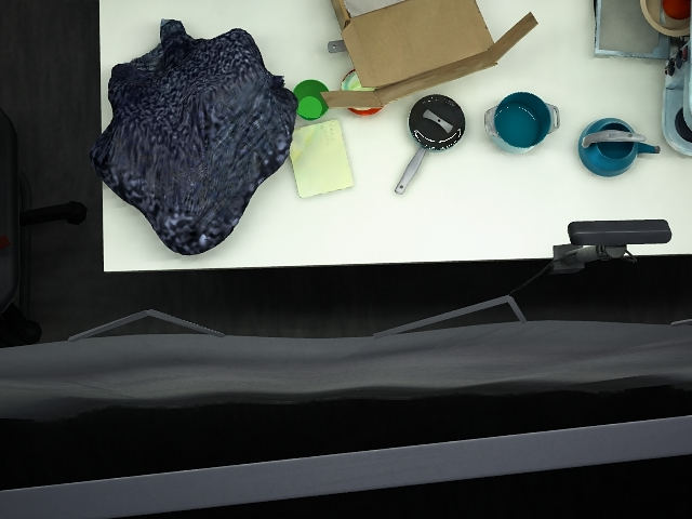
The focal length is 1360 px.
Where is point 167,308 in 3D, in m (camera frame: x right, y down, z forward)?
(-0.452, 0.124, 3.440)

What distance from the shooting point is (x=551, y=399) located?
136.38 inches

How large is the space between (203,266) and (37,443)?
37.70 inches

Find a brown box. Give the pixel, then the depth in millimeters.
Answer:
(376, 40), 2631 millimeters

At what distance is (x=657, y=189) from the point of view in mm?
2754

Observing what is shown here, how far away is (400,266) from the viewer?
3.485 m

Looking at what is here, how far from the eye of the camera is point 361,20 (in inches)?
104.24

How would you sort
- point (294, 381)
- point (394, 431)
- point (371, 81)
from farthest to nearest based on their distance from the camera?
point (394, 431) > point (371, 81) > point (294, 381)

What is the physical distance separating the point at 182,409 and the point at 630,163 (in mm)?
1328

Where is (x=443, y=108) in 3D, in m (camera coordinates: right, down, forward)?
(0.195, -0.300, 2.711)

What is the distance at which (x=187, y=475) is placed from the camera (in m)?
0.918

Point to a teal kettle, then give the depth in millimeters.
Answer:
(617, 154), 2756 millimeters

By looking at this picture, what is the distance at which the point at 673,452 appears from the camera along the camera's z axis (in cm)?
93.7

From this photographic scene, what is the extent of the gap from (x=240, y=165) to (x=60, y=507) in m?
1.693

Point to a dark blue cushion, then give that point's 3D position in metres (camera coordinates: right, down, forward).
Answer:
[199, 135], at (-0.274, -0.231, 2.546)

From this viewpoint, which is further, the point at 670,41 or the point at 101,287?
the point at 101,287

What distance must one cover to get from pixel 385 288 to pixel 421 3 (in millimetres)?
1001

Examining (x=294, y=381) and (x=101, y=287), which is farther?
(x=101, y=287)

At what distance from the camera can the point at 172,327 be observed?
3.435 meters

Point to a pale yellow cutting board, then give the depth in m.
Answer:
(313, 171), 2.712 m

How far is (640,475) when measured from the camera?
11.327 feet

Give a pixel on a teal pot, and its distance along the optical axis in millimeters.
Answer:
(522, 128), 2753 millimeters
